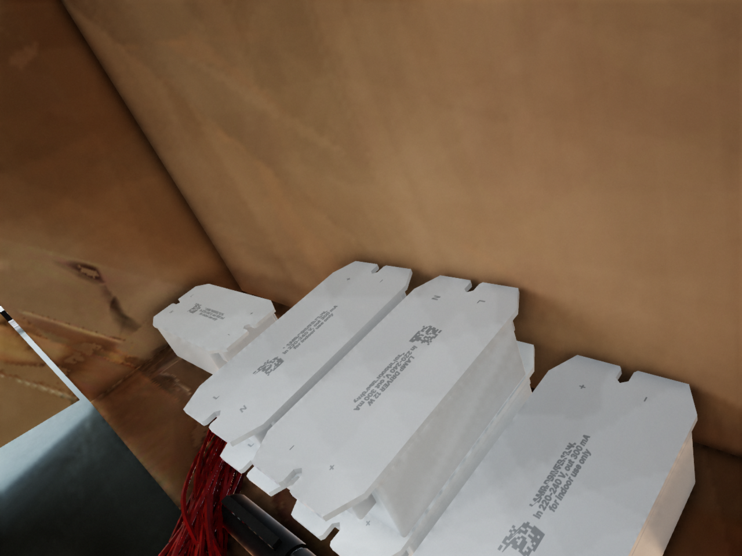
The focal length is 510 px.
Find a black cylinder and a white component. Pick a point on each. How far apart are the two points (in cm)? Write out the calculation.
Black cylinder: at (261, 529), depth ≈ 15.2 cm
White component: at (417, 370), depth ≈ 13.7 cm
Offset across the image ≈ 6.8 cm
Depth offset = 15.2 − 13.7 = 1.5 cm
Total distance = √(offset across the image² + depth offset²) = √(6.8² + 1.5²) = 7.0 cm
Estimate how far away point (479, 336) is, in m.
0.14
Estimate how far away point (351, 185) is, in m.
0.18
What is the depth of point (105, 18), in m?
0.23
